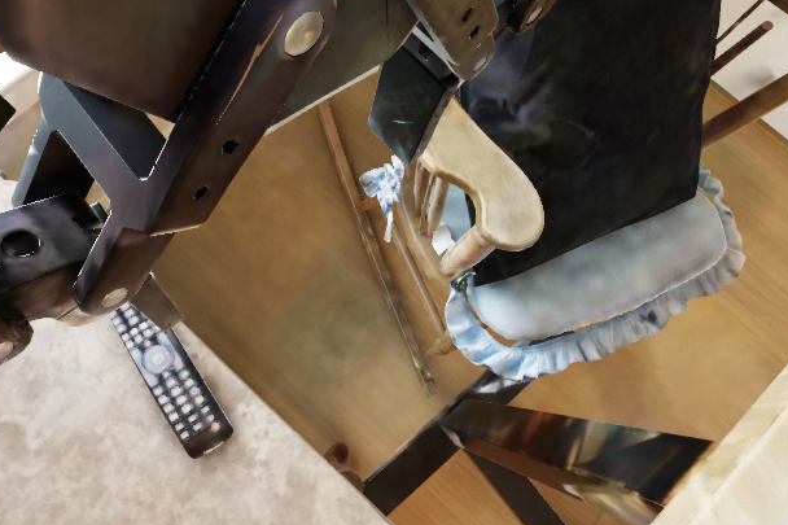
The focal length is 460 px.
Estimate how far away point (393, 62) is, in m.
0.132
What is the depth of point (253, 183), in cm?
110.1
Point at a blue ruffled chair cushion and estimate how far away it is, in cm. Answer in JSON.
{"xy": [635, 266], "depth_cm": 64.1}
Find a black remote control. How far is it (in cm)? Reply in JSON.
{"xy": [196, 420], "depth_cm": 44.4}
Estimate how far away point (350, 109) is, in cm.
117.2
